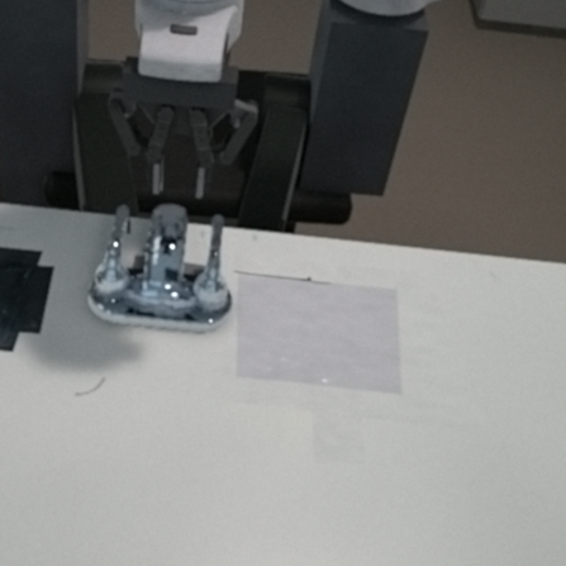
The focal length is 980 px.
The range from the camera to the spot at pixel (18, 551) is 769 mm.
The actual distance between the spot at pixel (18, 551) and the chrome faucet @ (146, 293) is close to 283 mm.
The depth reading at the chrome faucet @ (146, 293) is 950 mm.
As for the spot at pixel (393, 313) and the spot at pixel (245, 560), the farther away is the spot at pixel (393, 313).
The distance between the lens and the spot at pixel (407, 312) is 1018 mm.
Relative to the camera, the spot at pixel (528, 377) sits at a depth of 978 mm.
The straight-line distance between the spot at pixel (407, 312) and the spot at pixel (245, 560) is 336 mm.
